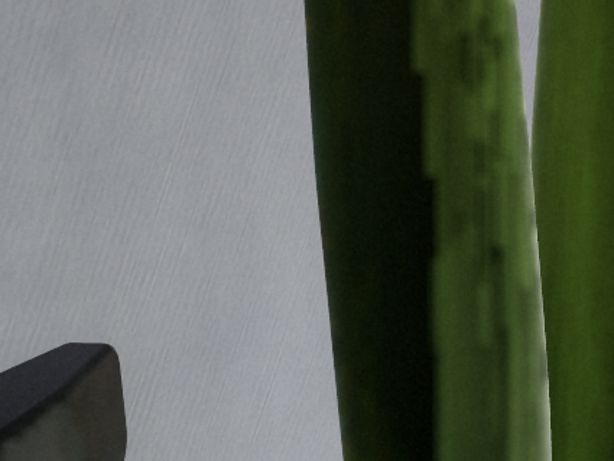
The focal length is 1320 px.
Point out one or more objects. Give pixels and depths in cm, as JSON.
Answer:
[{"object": "green onion", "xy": [588, 331], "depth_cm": 12.1}]

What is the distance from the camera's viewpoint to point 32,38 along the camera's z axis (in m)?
0.172

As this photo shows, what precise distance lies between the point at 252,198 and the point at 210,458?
43mm

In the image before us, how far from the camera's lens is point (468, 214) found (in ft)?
0.329

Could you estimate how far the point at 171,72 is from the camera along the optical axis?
0.616 feet

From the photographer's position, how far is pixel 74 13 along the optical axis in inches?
6.89

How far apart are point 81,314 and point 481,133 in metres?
0.102

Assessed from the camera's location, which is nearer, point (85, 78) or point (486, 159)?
point (486, 159)

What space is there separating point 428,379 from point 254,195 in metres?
0.102

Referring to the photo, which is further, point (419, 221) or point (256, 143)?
point (256, 143)

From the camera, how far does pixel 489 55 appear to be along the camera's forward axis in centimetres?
9.8

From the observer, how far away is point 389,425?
108 millimetres

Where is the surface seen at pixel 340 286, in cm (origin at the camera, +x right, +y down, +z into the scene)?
(0.3, 0.5, 10.6)

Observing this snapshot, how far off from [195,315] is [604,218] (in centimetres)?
9.7

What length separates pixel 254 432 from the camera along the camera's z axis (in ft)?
0.712

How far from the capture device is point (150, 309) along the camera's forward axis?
0.643ft

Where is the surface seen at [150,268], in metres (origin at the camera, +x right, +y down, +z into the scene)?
(-0.023, 0.006, 0.194)
